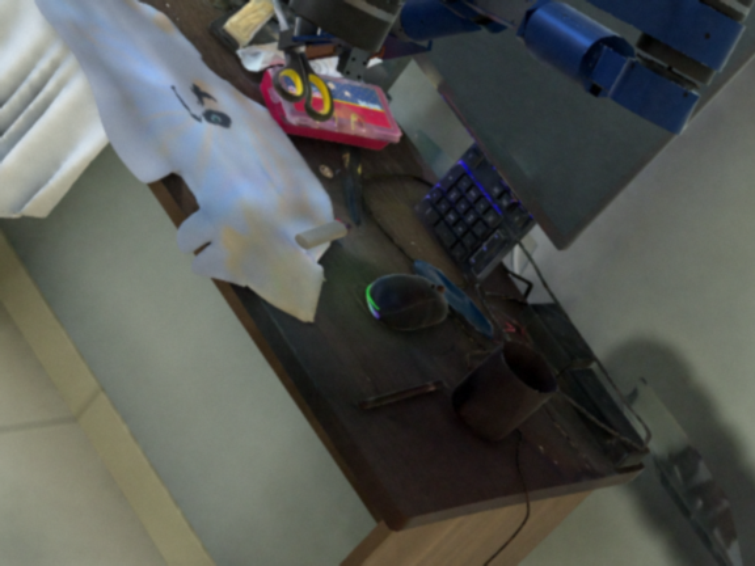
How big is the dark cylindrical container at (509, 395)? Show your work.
Real span: about 11.3 cm
Edges: (465, 425), (541, 356)
Span in pixels = sqrt((541 - 465)^2 + (425 - 356)^2) = 103 px
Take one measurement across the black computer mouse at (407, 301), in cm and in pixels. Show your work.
Real span: about 6.2 cm
Edges: (407, 275), (407, 329)
Span in pixels = 329 - 275 = 54 px
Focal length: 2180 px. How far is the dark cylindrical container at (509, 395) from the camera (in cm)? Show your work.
Distance from the camera = focal length * real span / span in pixels = 2180 * 11.3 / 103 = 239.2 cm
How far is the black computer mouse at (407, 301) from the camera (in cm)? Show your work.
Distance from the camera = focal length * real span / span in pixels = 2180 * 6.2 / 54 = 250.3 cm
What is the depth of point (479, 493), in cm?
230.8
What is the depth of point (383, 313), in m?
2.407
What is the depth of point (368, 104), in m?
2.635
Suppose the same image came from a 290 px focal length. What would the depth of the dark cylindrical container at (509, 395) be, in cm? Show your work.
Distance from the camera = focal length * real span / span in pixels = 290 * 11.3 / 103 = 31.8 cm
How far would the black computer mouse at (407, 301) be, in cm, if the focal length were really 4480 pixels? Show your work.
Distance from the camera = focal length * real span / span in pixels = 4480 * 6.2 / 54 = 514.4 cm
